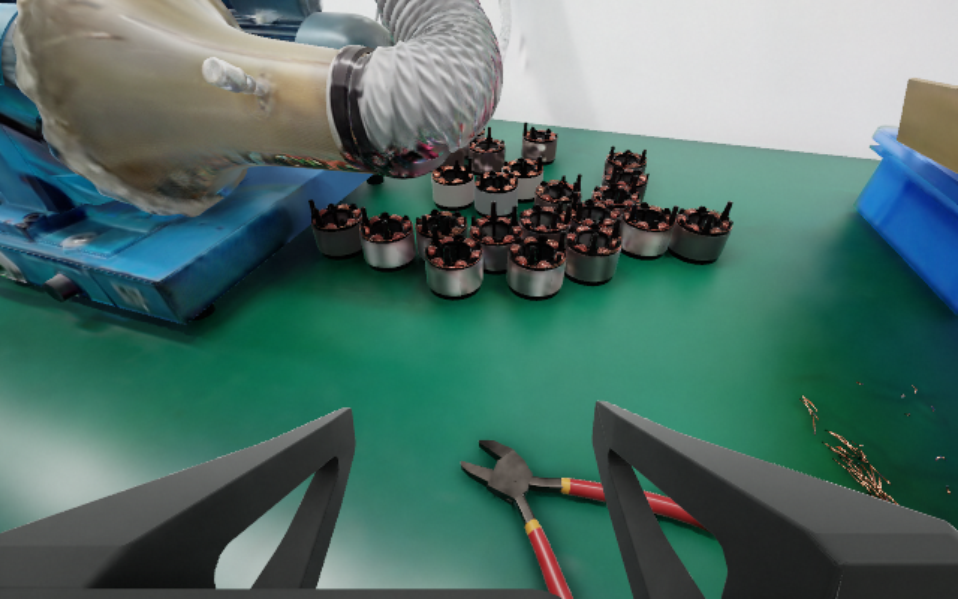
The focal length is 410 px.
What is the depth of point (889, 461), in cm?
23.8
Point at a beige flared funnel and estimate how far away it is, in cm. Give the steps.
Pixel: (157, 101)
Opposite edges: (37, 108), (495, 108)
Size in pixels = 495 − 37 = 458 px
Real size ≈ 27.6 cm
Distance from the camera = focal length × real size ÷ size in pixels = 410 × 27.6 ÷ 458 = 24.7 cm
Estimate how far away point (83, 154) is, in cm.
26.8
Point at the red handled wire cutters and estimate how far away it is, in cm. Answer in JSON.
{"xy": [517, 484], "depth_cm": 21.8}
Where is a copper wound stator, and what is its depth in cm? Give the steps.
Pixel: (386, 237)
Opposite edges: (361, 239), (414, 239)
Size in pixels = 414 − 361 = 53 px
Real size ≈ 4.7 cm
Distance from the camera = focal length × real size ÷ size in pixels = 410 × 4.7 ÷ 53 = 36.4 cm
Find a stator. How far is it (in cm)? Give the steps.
Pixel: (448, 271)
Opposite edges: (425, 262), (483, 262)
Size in pixels = 483 − 425 = 58 px
Real size ≈ 4.8 cm
Distance from the camera = focal length × real size ÷ size in pixels = 410 × 4.8 ÷ 58 = 33.9 cm
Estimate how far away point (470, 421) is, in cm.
26.0
